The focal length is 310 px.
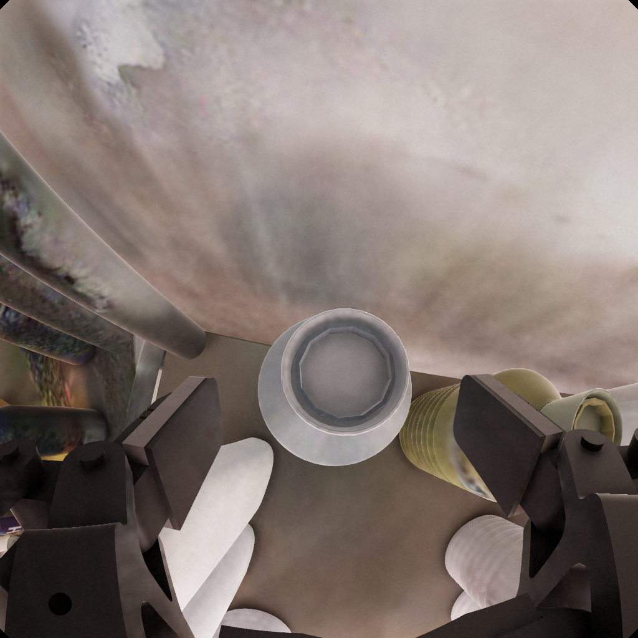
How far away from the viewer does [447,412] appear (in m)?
0.182

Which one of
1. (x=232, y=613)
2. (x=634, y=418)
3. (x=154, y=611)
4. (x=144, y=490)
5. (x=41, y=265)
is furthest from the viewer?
(x=232, y=613)

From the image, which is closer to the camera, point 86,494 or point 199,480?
point 86,494

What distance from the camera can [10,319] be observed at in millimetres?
177

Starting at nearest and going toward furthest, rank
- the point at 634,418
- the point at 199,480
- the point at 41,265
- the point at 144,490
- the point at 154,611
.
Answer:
the point at 154,611 < the point at 144,490 < the point at 199,480 < the point at 41,265 < the point at 634,418

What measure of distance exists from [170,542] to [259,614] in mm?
277

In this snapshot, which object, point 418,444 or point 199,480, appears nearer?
point 199,480

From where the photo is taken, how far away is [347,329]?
0.109m

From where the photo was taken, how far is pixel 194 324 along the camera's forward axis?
0.959ft

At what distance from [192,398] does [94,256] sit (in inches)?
5.10

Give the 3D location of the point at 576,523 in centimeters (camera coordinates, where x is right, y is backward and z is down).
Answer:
(3.4, -2.4, 2.7)

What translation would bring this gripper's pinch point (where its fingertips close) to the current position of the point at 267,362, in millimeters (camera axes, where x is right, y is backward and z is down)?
(-33, -75, -2)

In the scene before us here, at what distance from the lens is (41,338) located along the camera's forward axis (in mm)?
221

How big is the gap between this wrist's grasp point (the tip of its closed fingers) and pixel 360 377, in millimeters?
26

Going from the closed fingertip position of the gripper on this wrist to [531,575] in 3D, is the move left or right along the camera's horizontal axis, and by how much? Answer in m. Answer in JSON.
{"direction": "right", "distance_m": 0.030}

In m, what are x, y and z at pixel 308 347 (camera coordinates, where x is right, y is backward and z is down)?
(-0.004, -0.108, 0.010)

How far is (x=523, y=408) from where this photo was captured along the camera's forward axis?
55 mm

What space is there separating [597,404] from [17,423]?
1.300 ft

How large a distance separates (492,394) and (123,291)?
0.653 ft

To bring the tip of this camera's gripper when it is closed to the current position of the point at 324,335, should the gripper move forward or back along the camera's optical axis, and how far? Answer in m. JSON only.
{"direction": "forward", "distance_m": 0.027}

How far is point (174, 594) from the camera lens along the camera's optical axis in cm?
3.3

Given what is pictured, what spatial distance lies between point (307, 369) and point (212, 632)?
206 millimetres

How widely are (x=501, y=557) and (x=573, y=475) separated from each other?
24.5cm

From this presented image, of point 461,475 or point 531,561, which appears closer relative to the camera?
point 531,561

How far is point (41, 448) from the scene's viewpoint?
17.9cm

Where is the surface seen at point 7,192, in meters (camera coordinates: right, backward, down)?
(-0.125, -0.069, -0.050)

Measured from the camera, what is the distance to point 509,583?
0.134 meters
